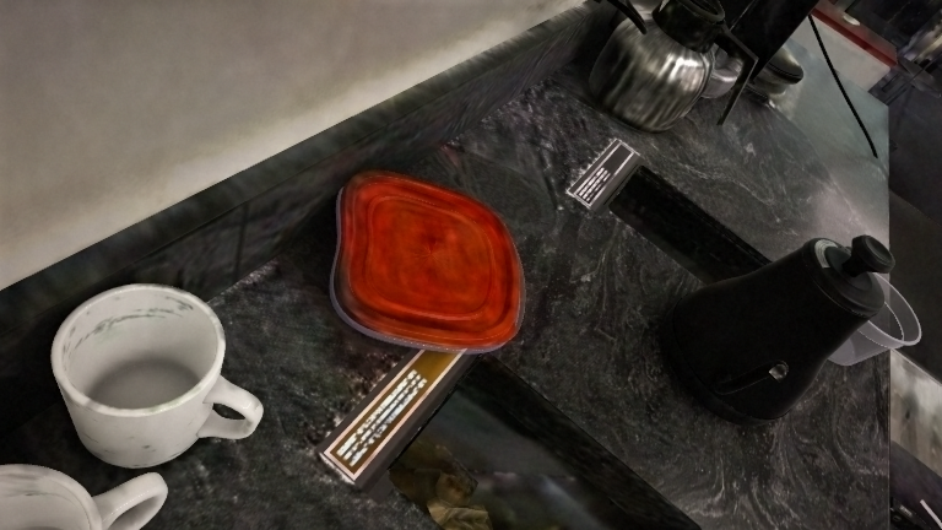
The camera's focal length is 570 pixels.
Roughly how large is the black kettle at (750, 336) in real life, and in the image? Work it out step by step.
Actual size ≈ 15.9 cm
Edge pixels: (694, 398), (809, 272)
Size in pixels = √((809 - 694)² + (398 - 272)²) = 171 px
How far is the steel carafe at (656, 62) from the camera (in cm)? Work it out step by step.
Actual size ≈ 20.2 cm
Edge pixels: (609, 38), (735, 102)
Size in pixels = √((735 - 609)² + (102 - 38)²) = 141 px
Distance from the camera = focal length × actual size / size in pixels = 570 × 20.2 / 141 = 81.7 cm
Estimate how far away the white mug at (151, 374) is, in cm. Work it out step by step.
Actual size ≈ 10.7 cm
Edge pixels: (116, 287), (183, 452)
Size in pixels = √((183 - 116)² + (452 - 287)²) = 178 px
Distance from the camera = focal length × actual size / size in pixels = 570 × 10.7 / 178 = 34.3 cm
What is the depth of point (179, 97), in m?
0.299
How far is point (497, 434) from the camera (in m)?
0.606
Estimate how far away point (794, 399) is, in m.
0.545
